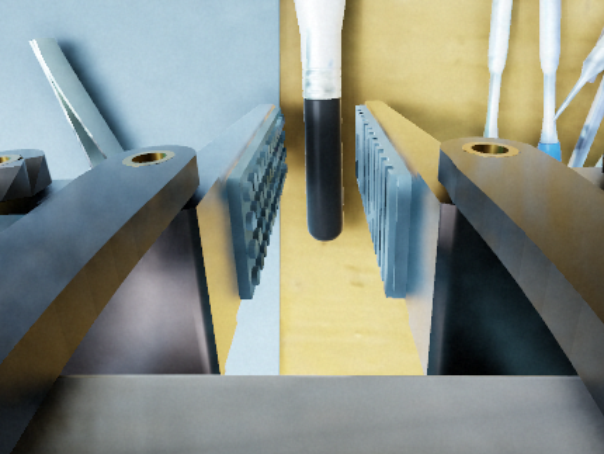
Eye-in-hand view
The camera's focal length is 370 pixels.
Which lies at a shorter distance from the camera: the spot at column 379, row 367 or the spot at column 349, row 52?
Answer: the spot at column 349, row 52
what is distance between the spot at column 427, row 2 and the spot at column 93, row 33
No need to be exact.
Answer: approx. 4 inches
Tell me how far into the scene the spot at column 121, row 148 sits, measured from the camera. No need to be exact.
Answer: approx. 5 inches
